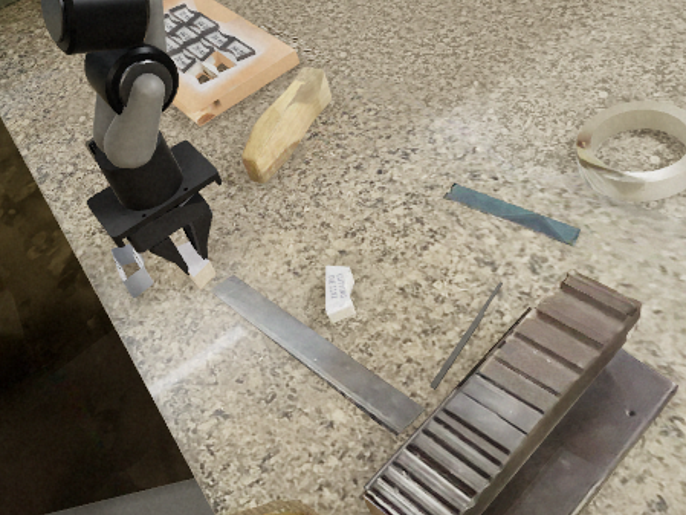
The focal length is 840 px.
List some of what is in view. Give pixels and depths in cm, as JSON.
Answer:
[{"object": "orange board", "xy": [249, 52], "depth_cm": 97.3}, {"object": "grey metal strip", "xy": [236, 294], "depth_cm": 74.8}, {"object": "wooden block", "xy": [284, 119], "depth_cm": 84.0}, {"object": "grooved steel anvil block", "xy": [563, 352], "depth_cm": 55.1}, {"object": "blue strip", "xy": [463, 193], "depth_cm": 76.5}]

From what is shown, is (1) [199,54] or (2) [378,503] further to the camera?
(1) [199,54]

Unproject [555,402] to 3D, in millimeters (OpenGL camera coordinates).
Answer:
(133, -91, -528)

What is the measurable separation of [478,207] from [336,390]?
21.6 centimetres

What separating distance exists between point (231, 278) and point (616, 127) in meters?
0.375

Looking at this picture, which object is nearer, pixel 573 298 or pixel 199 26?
pixel 573 298

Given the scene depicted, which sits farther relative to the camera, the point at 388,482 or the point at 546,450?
the point at 546,450

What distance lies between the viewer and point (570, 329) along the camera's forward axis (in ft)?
1.842

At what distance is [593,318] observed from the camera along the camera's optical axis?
563 millimetres

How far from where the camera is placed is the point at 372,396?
0.641 metres

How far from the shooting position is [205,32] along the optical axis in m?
1.030

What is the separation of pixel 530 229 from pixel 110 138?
35.1 centimetres

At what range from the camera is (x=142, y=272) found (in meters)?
0.771

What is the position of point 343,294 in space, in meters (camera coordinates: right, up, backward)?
(0.000, -0.030, -0.696)

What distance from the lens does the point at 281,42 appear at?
38.60 inches

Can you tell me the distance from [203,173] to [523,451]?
1.126 ft

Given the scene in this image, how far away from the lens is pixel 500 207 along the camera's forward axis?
0.743 meters

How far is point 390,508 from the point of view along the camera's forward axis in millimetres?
506
